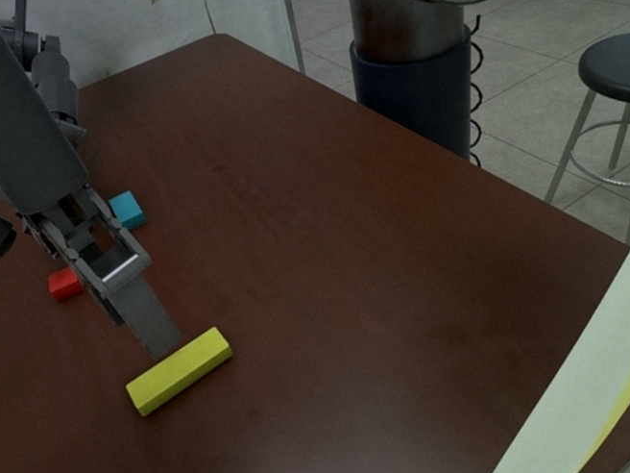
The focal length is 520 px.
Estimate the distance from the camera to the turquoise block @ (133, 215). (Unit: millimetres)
620 millimetres.

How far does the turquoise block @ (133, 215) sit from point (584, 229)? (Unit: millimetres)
About 487 millimetres apart.

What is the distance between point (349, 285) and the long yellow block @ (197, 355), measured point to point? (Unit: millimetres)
That's roughly 152 millimetres.

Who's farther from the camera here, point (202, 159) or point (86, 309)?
Looks like point (202, 159).

